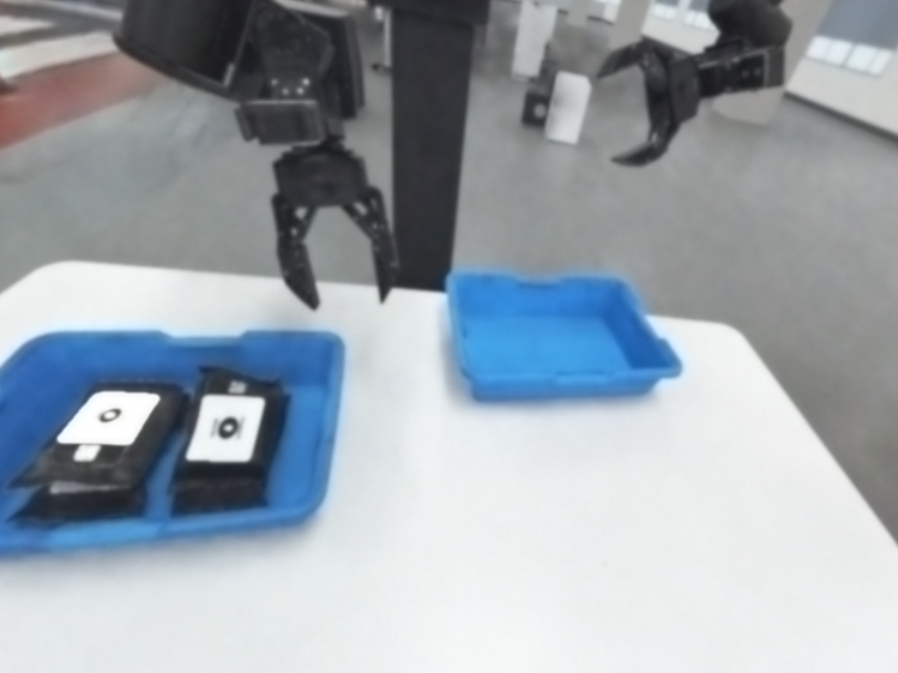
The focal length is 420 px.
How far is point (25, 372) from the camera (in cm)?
42.6
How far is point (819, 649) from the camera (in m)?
0.41
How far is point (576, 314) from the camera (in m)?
0.76
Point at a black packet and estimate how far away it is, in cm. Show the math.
Pixel: (227, 428)
Endpoints: (217, 487), (239, 371)
Span in pixels = √((239 - 217)² + (487 - 371)²) = 118 px
Physical span ≈ 12.1 cm
Depth = focal length × physical span / span in pixels = 420 × 12.1 / 118 = 43.1 cm
